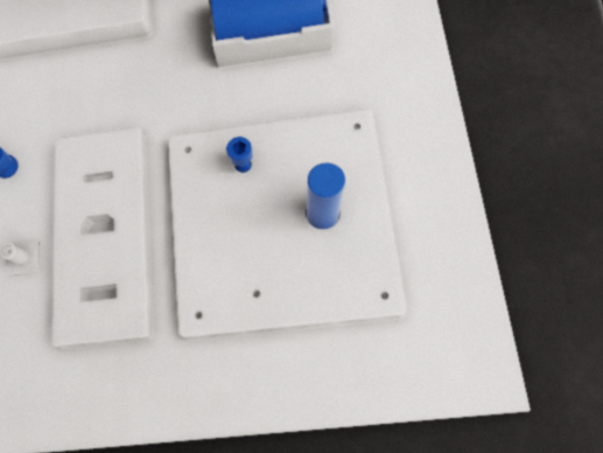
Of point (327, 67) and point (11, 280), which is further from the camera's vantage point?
point (327, 67)

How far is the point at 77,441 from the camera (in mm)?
229

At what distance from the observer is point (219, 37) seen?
278mm

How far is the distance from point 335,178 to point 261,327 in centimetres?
7.9

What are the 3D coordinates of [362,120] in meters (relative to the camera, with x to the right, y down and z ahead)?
(0.030, -0.054, 0.276)

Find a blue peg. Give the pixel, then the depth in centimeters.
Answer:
(318,207), 23.0 centimeters

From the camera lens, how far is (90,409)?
234 millimetres

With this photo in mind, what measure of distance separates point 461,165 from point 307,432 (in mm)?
157

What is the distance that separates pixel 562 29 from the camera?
12.19 inches

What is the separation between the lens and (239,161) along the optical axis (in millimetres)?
250

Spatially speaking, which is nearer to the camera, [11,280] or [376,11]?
[11,280]

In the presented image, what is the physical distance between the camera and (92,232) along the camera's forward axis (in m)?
0.27

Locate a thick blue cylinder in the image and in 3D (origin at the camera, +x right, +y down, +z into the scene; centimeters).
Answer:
(298, 6), at (-0.4, -11.3, 27.4)

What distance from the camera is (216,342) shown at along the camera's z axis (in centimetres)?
24.5

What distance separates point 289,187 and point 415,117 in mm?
80

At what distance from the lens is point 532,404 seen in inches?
9.60

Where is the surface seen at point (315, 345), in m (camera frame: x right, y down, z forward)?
(0.006, 0.058, 0.245)

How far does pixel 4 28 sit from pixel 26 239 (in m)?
0.13
